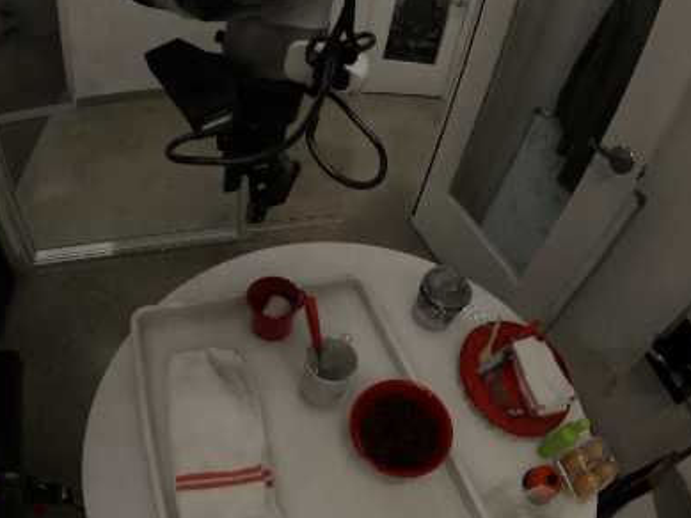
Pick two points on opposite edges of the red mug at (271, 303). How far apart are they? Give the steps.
Physical span ≈ 11.1 cm
Endpoints: (257, 336), (284, 278)
Apparent span = √((284 - 257)² + (336 - 278)²) = 64 px
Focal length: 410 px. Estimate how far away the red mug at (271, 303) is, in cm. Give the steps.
Depth = focal length × physical span / apparent span = 410 × 11.1 / 64 = 71.1 cm
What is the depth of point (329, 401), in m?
0.597
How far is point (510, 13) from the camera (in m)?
1.271
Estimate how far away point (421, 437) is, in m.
0.573
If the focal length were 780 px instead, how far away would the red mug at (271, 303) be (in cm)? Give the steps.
Depth = focal length × physical span / apparent span = 780 × 11.1 / 64 = 135.3 cm
